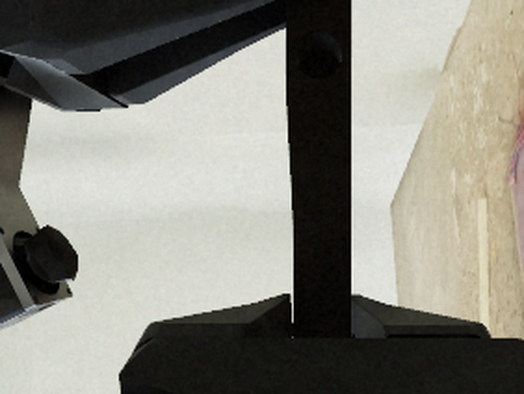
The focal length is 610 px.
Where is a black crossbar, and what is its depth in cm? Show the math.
Pixel: (331, 21)
Endpoints: (288, 146), (350, 146)
Span in the image = 350 - 288 = 62 px
Actual span ≈ 1.7 cm
Distance from the camera = focal length · actual span / span in the image = 610 · 1.7 / 62 = 16.7 cm
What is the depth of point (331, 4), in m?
0.165
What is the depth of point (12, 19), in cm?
14.4
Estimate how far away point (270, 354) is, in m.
0.100
